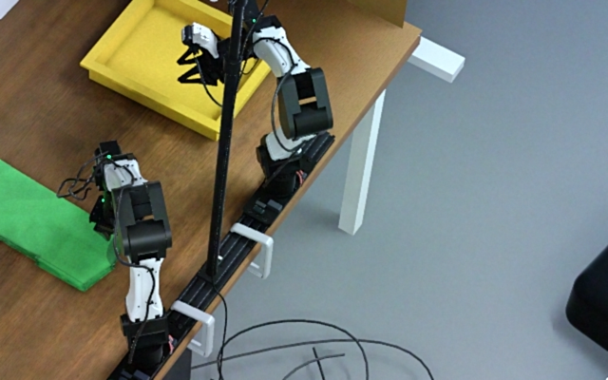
Seen from the camera, the point at x=49, y=313 lies at a depth of 13 feet.
Relative to the camera, the point at x=382, y=345 sits at a depth of 16 feet.
Looking through the camera, the point at x=171, y=181 is about 14 feet away.
